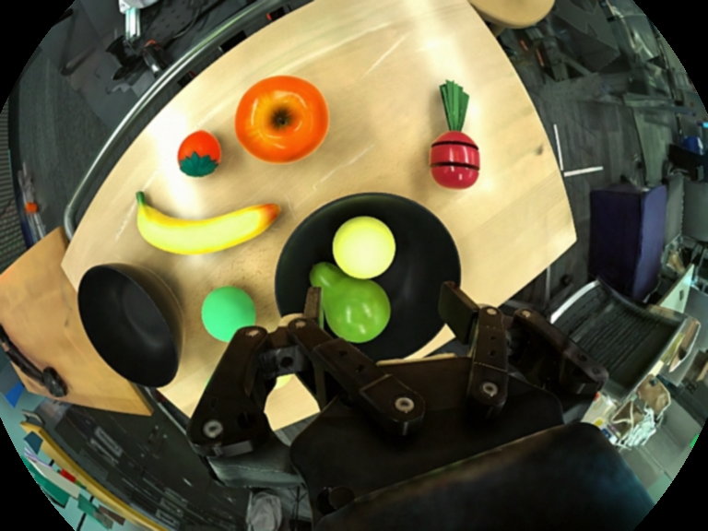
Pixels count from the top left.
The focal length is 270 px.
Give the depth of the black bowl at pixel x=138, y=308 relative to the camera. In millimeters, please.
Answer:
Around 279 mm
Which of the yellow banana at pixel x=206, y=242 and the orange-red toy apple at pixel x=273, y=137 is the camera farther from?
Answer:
The yellow banana
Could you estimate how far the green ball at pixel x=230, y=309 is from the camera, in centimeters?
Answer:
Around 23.8 cm
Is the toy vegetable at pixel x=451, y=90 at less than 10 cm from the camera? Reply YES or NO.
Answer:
NO
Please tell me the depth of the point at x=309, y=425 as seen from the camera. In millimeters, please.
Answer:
Around 61 mm
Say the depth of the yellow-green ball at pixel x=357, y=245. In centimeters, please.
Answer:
Around 22.2 cm
